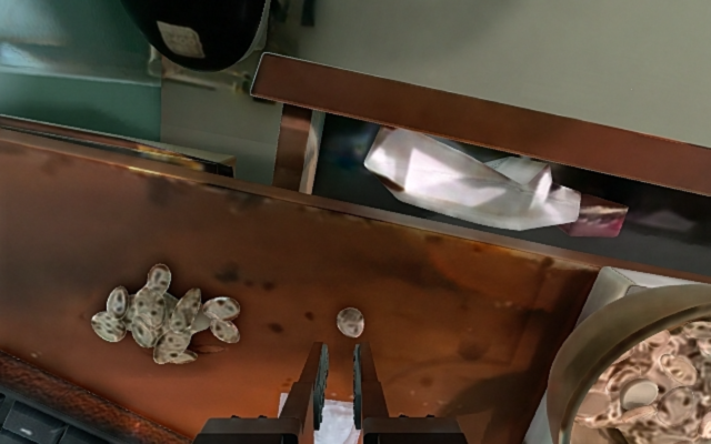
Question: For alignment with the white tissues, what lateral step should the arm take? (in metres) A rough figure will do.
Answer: right by 0.09

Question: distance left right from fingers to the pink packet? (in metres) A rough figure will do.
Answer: right by 0.19

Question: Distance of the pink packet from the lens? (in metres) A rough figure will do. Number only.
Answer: 0.26

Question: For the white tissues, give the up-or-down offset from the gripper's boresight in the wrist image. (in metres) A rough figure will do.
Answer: up by 0.08

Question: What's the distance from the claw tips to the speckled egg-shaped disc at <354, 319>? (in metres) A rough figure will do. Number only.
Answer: 0.02

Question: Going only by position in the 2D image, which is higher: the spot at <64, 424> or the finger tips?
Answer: the finger tips

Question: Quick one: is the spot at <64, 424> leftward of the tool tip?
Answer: yes

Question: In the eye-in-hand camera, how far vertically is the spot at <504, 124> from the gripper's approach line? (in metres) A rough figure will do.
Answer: up by 0.11

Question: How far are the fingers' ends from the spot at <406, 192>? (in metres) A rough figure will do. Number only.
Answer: 0.12

